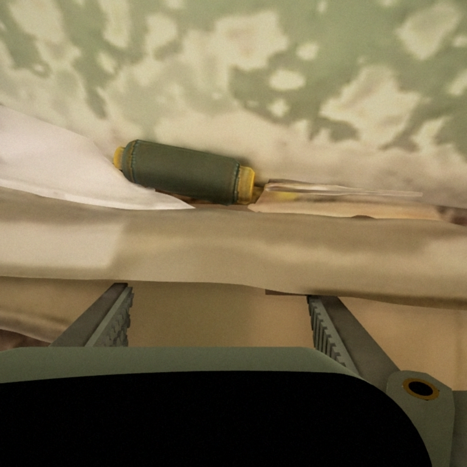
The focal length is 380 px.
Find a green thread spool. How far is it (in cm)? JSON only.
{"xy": [141, 159], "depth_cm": 15.5}
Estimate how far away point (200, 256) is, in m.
0.12
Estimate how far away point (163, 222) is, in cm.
13.3
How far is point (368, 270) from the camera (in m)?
0.12
